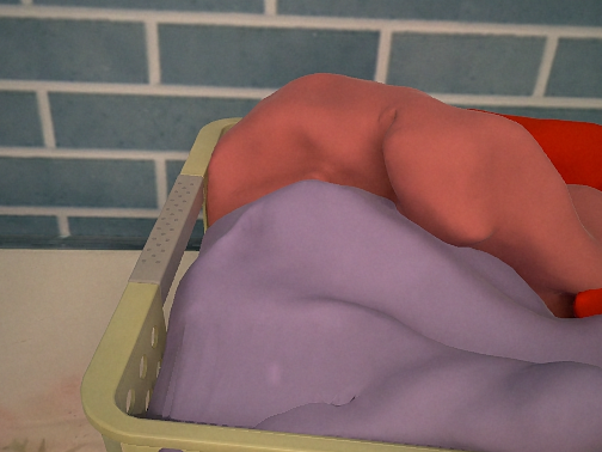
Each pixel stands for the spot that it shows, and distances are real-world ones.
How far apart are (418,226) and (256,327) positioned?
0.076 metres

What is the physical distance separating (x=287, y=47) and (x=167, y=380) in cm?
21.0

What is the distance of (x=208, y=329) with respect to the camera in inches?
8.65

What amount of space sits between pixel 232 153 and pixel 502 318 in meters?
0.136

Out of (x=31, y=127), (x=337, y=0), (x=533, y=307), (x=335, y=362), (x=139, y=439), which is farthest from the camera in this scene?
(x=31, y=127)

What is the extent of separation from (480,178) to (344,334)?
76 mm

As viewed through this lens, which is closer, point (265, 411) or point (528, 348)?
point (265, 411)

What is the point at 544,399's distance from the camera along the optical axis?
0.548 ft

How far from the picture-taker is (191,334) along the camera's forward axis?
22.1 centimetres

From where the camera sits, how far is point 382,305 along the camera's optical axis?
23.1 centimetres

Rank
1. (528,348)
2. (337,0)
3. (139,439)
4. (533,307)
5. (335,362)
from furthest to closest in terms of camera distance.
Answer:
(337,0), (533,307), (528,348), (335,362), (139,439)

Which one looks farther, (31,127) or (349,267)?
(31,127)

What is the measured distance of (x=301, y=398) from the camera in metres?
0.196

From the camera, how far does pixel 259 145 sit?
0.965 feet

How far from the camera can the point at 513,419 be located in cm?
17.0

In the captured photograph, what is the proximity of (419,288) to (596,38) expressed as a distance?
8.56 inches

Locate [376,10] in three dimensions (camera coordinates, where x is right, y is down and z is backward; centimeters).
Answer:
(4.0, -11.3, -35.6)

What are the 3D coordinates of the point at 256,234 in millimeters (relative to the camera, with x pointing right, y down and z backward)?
(-17, 3, -256)

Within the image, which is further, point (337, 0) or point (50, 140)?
point (50, 140)

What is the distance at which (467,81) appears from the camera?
0.381 metres

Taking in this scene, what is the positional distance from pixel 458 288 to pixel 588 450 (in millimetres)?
78

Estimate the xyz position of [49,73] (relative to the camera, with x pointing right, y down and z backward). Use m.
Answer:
(-0.137, -0.083, -0.366)

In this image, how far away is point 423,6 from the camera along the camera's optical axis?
356 millimetres
